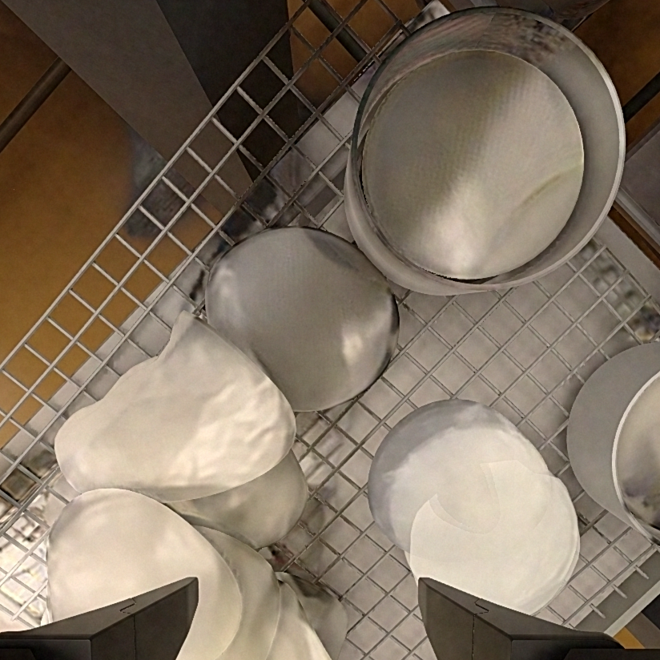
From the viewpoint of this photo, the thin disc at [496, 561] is 34.0 centimeters away.
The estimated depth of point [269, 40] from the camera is 45.2 centimeters.
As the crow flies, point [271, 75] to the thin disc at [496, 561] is 49.6 centimeters.
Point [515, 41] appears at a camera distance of 26.2 centimeters.
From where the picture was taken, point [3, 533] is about 32.9 centimeters away.
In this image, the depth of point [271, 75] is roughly 49.9 centimeters.
